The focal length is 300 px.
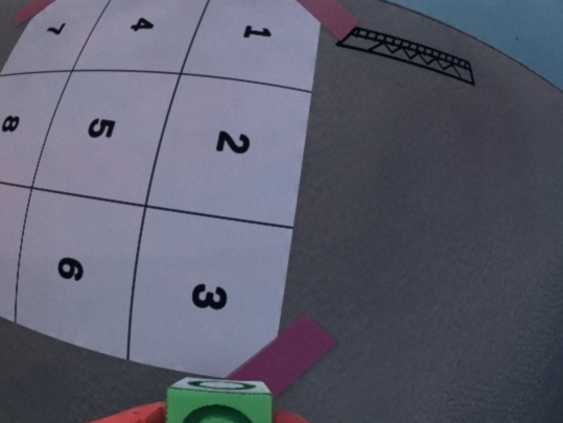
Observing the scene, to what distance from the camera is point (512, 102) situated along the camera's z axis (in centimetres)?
14.5

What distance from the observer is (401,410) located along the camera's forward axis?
106 mm

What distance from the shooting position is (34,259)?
9.7cm

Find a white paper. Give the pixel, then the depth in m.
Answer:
[99,171], 0.107 m

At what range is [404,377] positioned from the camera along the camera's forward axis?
0.11 meters

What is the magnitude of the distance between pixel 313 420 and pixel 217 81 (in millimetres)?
146

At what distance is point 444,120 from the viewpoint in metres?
0.13

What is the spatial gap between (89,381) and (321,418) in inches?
3.76

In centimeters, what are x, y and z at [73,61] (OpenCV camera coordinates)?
(-10.3, -7.5, 11.3)

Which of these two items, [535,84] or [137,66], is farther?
[535,84]

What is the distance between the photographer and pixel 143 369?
0.10 meters

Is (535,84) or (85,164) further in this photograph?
(535,84)

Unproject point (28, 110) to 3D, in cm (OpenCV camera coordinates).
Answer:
(-12.3, -5.0, 10.7)

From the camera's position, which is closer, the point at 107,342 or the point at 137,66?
the point at 107,342

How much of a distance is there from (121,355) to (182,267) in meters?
0.04

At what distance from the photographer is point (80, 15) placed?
11.8cm

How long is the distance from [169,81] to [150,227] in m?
0.06

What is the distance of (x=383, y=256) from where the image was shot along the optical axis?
0.12 metres
